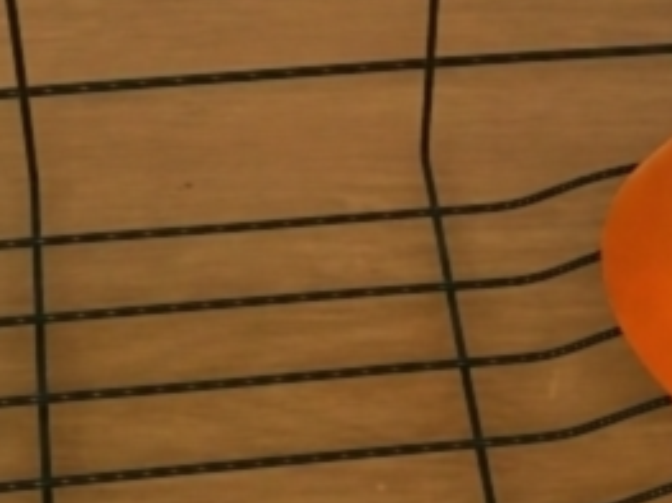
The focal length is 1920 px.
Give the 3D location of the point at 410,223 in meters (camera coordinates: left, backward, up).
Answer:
(-0.023, -0.603, 0.009)

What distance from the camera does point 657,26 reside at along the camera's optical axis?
0.66 meters

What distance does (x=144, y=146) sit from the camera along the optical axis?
2.028 feet

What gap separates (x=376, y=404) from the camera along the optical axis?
56.2cm

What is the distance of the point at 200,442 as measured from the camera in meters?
0.55

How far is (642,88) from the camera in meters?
0.64

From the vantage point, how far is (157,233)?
0.56m

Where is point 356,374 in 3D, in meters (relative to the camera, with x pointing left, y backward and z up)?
(-0.006, -0.536, -0.034)

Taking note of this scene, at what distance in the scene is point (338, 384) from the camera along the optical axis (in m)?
0.57

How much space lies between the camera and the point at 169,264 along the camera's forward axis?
0.59m

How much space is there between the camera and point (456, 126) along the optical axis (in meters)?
0.63
